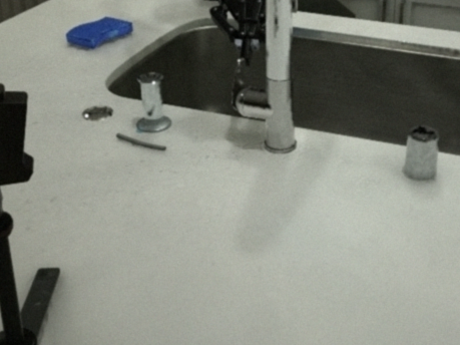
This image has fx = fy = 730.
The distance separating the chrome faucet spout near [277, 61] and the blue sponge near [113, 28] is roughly 551 millimeters.
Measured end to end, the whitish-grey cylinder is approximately 73 millimeters.
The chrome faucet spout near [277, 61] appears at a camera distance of 1001 millimeters.
